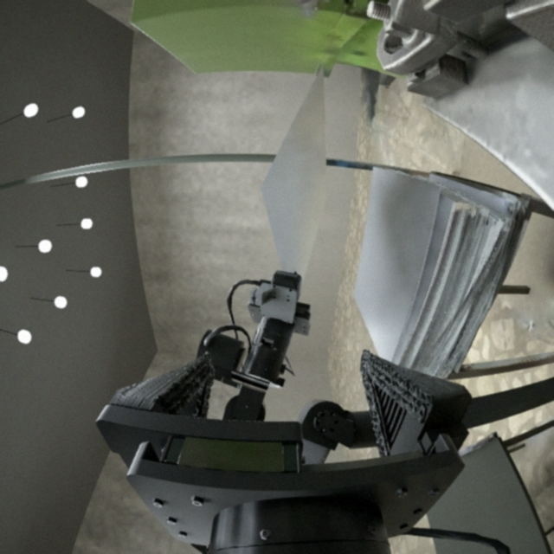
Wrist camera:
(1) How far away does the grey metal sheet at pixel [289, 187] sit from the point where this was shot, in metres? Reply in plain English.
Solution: In this image, the depth of the grey metal sheet at pixel [289, 187] is roughly 0.351 metres.
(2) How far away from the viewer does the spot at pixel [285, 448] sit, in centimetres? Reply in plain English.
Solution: From the lens, the spot at pixel [285, 448] is about 7.0 centimetres away.
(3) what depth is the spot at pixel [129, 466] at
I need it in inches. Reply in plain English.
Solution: The depth of the spot at pixel [129, 466] is 3.4 inches.
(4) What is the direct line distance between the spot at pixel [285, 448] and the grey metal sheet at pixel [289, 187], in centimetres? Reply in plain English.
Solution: Straight-line distance, the spot at pixel [285, 448] to the grey metal sheet at pixel [289, 187]: 32.7 centimetres.
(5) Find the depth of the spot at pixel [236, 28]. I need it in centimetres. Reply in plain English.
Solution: The estimated depth of the spot at pixel [236, 28] from the camera is 77.1 centimetres.
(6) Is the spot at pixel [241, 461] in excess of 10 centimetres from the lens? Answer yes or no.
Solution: no
